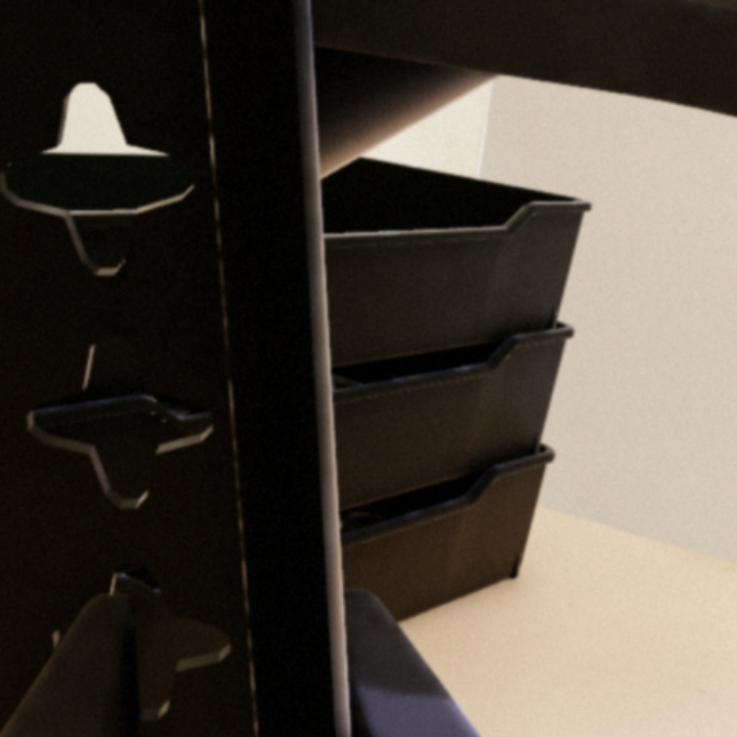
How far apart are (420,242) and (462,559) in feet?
0.51

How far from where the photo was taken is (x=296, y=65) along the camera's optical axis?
0.06m

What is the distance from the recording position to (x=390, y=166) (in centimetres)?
67.9

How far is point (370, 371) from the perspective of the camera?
27.40 inches

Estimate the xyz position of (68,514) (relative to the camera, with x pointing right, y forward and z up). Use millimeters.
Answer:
(-27, 128, -13)

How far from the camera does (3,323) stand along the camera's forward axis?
12.1 cm

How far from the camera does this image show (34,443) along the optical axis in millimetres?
125

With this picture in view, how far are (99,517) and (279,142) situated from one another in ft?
0.24

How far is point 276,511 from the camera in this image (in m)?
0.07

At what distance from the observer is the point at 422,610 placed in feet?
1.94

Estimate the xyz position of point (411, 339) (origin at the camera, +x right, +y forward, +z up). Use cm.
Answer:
(1.6, 53.7, 1.1)

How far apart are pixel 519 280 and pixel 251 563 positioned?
527mm

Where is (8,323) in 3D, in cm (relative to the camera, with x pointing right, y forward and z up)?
(-3.1, 12.1, 0.4)

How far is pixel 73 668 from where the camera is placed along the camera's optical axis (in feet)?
0.30

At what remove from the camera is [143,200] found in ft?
2.15
